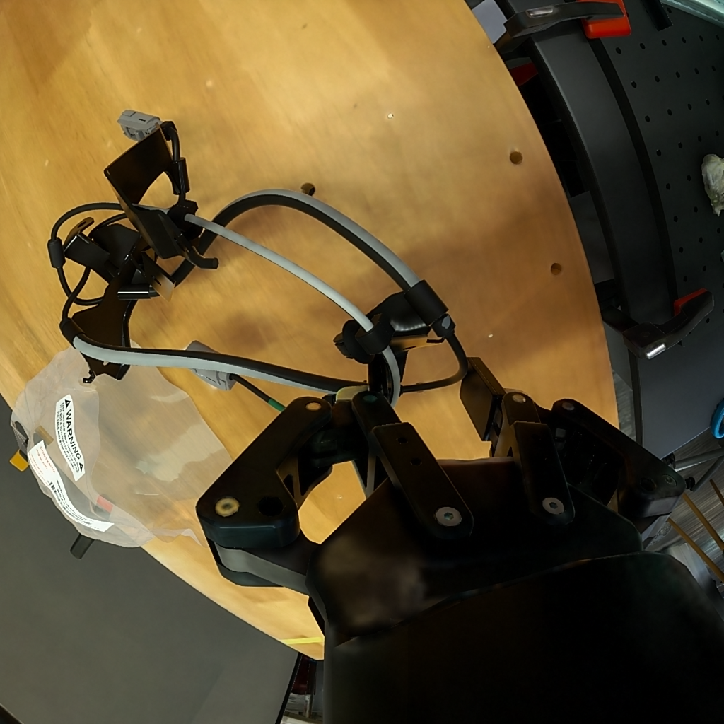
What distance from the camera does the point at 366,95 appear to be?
18.4cm

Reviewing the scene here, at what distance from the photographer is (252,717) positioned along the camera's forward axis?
0.637m

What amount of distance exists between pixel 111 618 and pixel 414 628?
2.787ft

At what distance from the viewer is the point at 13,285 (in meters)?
0.243

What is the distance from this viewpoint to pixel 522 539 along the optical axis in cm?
7.0

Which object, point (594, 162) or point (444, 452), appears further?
point (444, 452)

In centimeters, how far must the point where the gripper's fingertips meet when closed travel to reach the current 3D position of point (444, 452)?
15.7

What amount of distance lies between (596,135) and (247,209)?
22.8cm

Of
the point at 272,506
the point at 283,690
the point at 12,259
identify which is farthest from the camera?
the point at 283,690

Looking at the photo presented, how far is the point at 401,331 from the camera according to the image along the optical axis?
0.469 ft

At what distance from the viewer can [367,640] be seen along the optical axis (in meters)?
0.043

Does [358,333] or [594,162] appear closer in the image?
[358,333]

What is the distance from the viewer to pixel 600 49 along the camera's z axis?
0.476ft

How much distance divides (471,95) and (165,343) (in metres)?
0.281

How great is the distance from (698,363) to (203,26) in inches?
19.55

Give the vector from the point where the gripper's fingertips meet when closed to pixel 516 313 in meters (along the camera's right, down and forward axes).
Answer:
(0.081, -0.040, 0.075)

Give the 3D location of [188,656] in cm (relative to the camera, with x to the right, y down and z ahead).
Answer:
(-41.0, 69.5, 61.2)

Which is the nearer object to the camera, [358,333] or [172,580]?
[358,333]

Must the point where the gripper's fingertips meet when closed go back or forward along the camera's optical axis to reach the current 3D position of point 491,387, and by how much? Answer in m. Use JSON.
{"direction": "back", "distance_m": 0.033}

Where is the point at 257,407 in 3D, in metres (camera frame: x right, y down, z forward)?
(-0.085, 0.037, 0.290)

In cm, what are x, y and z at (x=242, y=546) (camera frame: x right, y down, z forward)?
(-2.7, 4.1, 7.3)

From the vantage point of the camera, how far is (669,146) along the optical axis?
0.166m

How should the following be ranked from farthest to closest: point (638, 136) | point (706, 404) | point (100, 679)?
point (100, 679) → point (706, 404) → point (638, 136)

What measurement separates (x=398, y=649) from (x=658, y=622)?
0.033 metres

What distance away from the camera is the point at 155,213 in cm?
10.3

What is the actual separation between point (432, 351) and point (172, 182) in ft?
0.646

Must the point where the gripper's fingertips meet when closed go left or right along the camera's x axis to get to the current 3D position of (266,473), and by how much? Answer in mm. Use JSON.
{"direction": "left", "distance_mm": 52}
